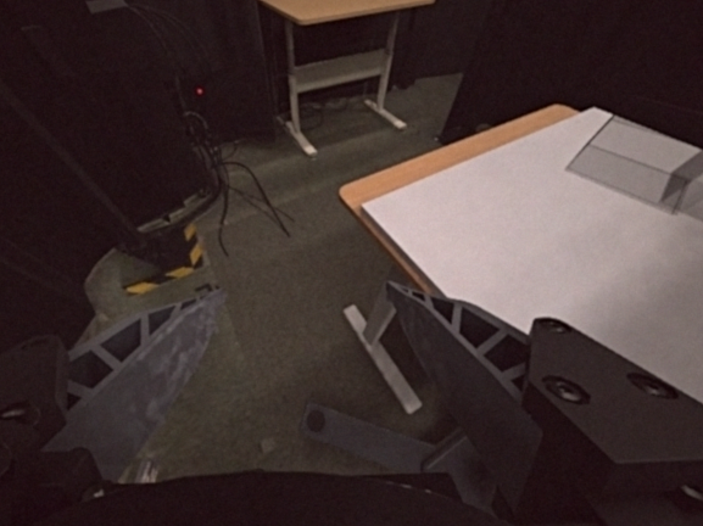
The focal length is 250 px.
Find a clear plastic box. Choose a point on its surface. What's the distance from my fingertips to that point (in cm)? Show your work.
Where the fingertips would meet: at (306, 301), depth ≈ 12.6 cm
Clear plastic box: at (656, 172), depth ≈ 45.5 cm
Forward = object depth - fingertip depth = 45.5 - 12.6 = 32.9 cm
Right of the fingertips ≈ 62.3 cm
Down from the fingertips ≈ -17.1 cm
Distance = sqrt(forward^2 + right^2 + down^2) = sqrt(32.9^2 + 62.3^2 + (-17.1)^2) = 72.5 cm
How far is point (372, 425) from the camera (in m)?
0.746
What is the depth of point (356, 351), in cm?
99.8
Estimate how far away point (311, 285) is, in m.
1.171
